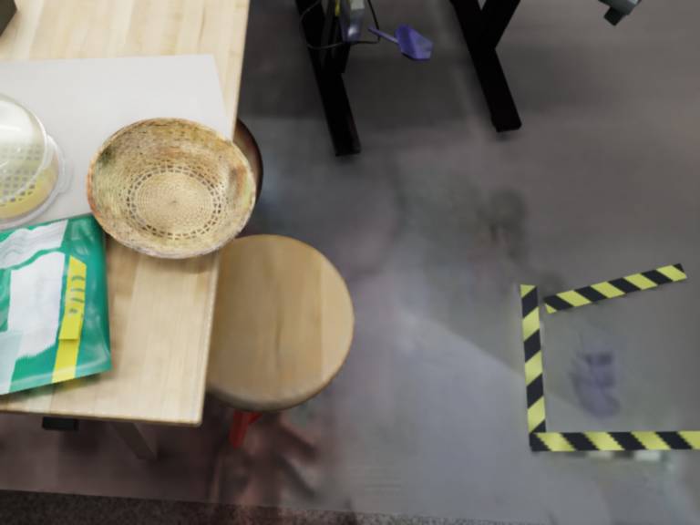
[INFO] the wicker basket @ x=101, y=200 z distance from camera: 103 centimeters.
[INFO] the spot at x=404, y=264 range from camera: 214 centimeters.
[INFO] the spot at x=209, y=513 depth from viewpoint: 182 centimeters.
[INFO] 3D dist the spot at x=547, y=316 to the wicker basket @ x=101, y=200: 145 centimeters.
